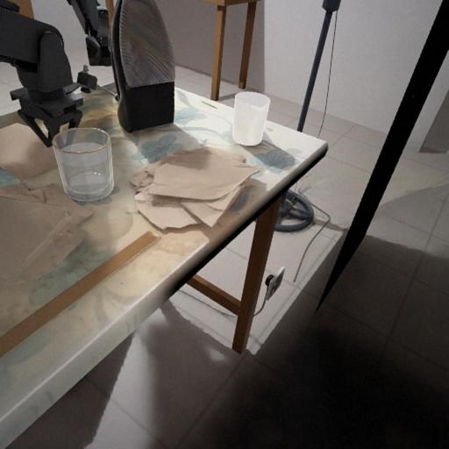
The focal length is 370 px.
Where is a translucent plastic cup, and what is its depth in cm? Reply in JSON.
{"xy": [245, 107], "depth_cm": 76.9}
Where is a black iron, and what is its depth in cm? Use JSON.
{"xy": [133, 47], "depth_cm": 73.3}
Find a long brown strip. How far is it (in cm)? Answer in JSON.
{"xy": [93, 277], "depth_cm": 49.6}
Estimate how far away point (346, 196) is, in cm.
216.6
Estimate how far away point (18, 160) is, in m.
0.690
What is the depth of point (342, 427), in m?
1.160
